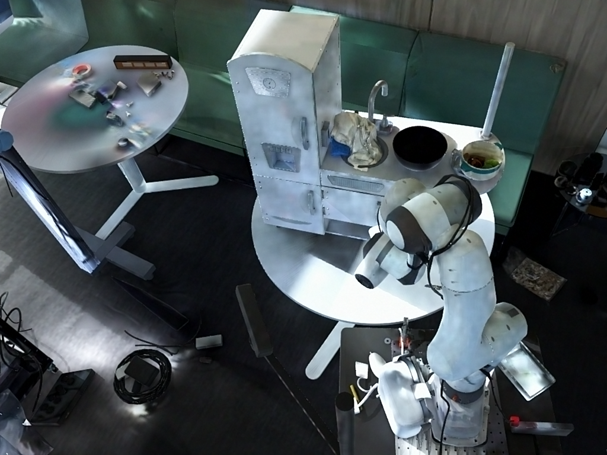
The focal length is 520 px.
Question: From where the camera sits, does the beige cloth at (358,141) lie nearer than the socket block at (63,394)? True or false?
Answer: True

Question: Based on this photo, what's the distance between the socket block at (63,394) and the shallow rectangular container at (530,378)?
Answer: 7.0 feet

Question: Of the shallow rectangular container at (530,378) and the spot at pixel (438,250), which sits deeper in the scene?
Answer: The shallow rectangular container at (530,378)

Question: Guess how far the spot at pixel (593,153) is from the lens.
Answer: 8.8 feet

